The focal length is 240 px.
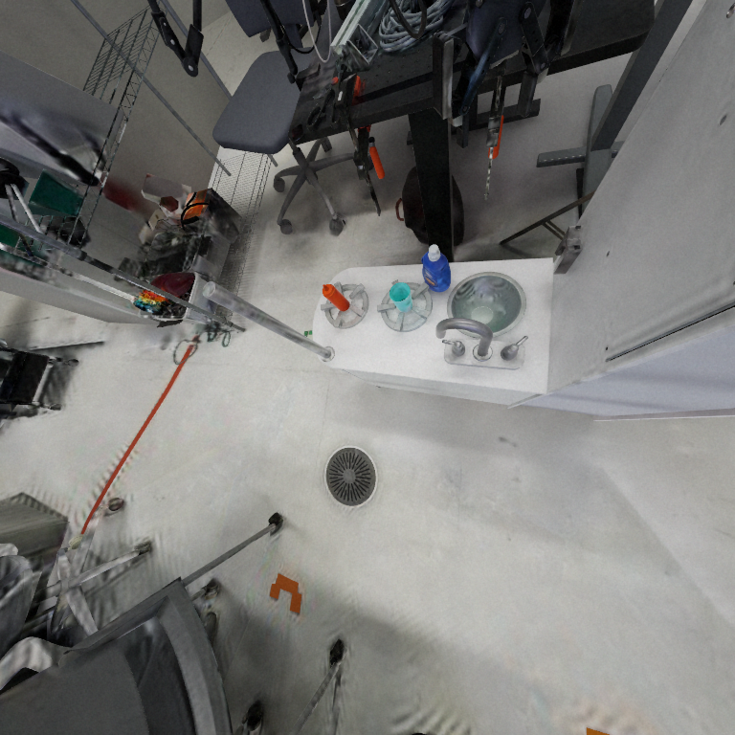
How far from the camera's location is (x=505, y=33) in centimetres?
24.5

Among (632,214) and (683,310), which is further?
(632,214)

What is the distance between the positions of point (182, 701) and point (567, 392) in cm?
120.7

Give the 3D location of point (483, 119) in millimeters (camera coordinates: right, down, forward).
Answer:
(559, -1194, 1165)

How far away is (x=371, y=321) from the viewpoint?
64.8 cm

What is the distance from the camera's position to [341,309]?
0.657 metres

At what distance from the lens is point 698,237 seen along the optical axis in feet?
0.610

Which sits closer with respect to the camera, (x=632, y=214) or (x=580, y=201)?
(x=632, y=214)

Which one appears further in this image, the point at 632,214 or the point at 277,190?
the point at 277,190

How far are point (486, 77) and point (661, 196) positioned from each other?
1.150 feet

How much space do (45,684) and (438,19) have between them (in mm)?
1454

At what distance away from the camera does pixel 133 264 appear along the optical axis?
56.09 inches

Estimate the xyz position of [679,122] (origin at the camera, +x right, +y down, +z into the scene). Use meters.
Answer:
(0.280, -0.219, 0.217)

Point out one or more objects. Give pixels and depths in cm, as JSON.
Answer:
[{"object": "faucet spout", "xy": [471, 324], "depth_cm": 39.7}, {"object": "blue bottle", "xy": [434, 270], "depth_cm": 52.4}, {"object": "office chair", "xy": [252, 107], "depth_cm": 102.9}]

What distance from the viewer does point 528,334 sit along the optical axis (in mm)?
513

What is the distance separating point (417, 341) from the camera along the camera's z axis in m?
0.593

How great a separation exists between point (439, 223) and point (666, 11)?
2.355 ft

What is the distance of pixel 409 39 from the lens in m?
0.439
